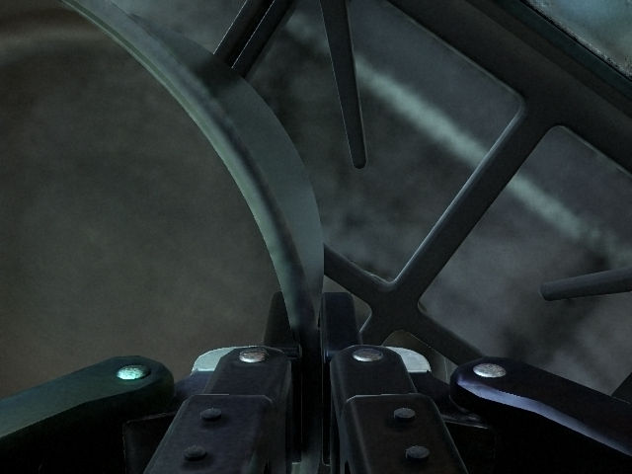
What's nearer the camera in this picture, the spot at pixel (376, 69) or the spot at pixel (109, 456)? the spot at pixel (109, 456)
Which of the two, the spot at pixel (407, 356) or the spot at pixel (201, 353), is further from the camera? the spot at pixel (201, 353)
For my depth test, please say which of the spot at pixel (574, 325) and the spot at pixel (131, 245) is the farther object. the spot at pixel (574, 325)
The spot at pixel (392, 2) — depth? 10.4 inches
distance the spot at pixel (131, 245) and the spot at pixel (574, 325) 9.0 inches
